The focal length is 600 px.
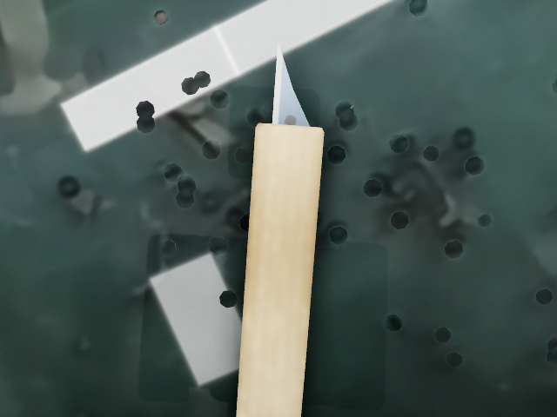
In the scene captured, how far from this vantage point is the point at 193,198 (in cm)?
13.8

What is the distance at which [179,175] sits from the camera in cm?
13.7

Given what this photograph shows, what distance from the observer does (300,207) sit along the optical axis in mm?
132

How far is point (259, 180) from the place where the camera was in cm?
13.1

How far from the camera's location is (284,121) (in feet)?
0.434

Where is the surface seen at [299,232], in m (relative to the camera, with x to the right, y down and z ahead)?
(0.005, 0.005, 0.133)

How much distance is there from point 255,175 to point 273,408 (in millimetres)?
53

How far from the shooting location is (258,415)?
13.7cm

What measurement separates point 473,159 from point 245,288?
0.060 meters

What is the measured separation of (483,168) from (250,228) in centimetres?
5.5

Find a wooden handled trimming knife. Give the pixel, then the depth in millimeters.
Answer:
[282,360], 136 millimeters

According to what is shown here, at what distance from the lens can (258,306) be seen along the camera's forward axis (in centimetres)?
13.4

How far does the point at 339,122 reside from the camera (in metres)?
0.136

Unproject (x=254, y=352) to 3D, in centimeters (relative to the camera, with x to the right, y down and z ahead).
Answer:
(-0.5, 3.3, 13.6)
